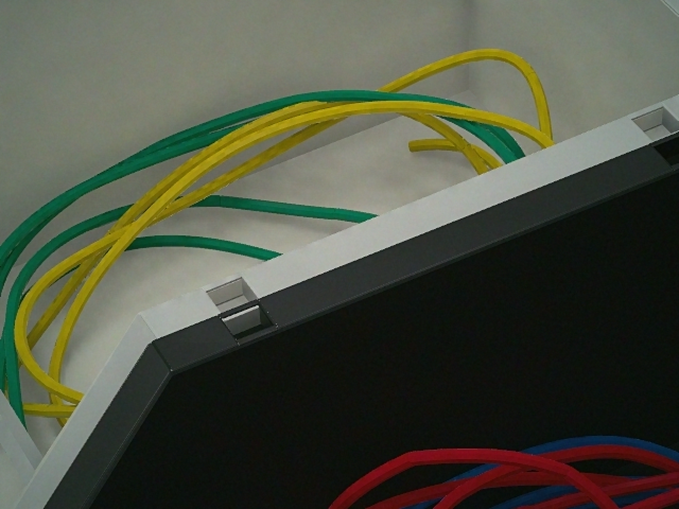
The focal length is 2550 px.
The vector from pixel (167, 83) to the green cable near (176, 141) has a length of 0.015 metres.
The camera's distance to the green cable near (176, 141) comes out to 0.570 metres.
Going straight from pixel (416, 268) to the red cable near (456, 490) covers 0.046 metres.
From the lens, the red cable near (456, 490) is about 0.475 metres away.
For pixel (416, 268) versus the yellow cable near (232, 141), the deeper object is the yellow cable near (232, 141).
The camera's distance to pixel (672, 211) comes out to 0.480 metres.
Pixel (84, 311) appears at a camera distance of 0.561 metres.
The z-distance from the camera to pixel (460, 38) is 0.599 metres.
